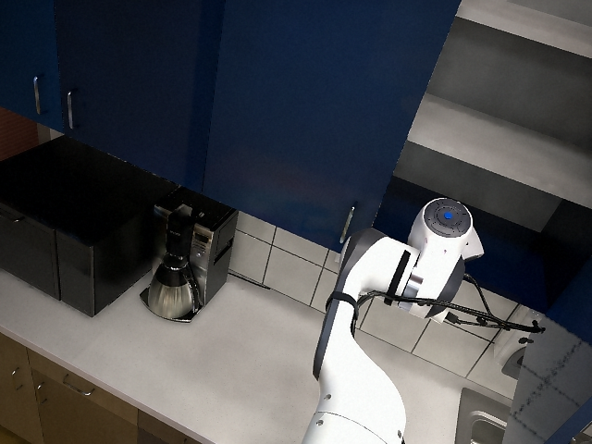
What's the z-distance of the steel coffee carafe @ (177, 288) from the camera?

approximately 1.50 m

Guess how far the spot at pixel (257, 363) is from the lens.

approximately 1.51 m

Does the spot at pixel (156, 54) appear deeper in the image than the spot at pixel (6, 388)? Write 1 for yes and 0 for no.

0

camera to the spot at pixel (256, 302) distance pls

approximately 1.72 m

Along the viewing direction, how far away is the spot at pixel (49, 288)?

approximately 1.49 m

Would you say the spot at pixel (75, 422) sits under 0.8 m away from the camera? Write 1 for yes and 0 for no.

0

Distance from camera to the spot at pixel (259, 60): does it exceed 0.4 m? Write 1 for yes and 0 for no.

1

